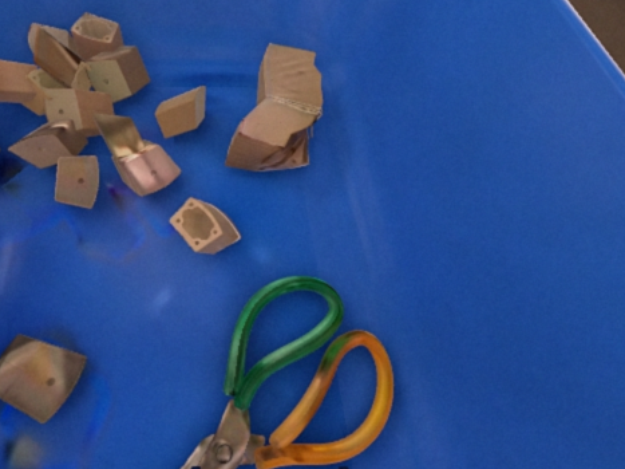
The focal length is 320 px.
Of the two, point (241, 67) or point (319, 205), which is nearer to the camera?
point (319, 205)

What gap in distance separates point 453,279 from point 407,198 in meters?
0.068

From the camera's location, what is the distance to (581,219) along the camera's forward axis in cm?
17.9

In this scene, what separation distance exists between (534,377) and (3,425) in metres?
0.305

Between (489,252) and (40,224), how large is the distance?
31.4cm

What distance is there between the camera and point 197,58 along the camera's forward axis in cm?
31.9

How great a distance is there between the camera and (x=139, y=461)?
18.6cm

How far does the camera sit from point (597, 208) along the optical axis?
174mm

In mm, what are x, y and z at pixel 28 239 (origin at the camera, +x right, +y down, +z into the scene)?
(-220, 3, 212)

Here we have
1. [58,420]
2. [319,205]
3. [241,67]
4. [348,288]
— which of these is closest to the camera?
[58,420]

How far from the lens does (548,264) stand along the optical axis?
188 millimetres

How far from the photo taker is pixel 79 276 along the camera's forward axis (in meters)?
0.213

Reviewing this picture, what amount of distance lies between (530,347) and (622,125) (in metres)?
0.113

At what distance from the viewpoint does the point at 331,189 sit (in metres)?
0.299

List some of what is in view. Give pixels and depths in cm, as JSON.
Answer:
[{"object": "scissors", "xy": [237, 446], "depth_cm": 19.4}]

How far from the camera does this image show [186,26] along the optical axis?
1.005ft

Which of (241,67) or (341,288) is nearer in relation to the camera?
(341,288)

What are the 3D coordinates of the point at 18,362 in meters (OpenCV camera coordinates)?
(-0.176, 0.075, 0.164)
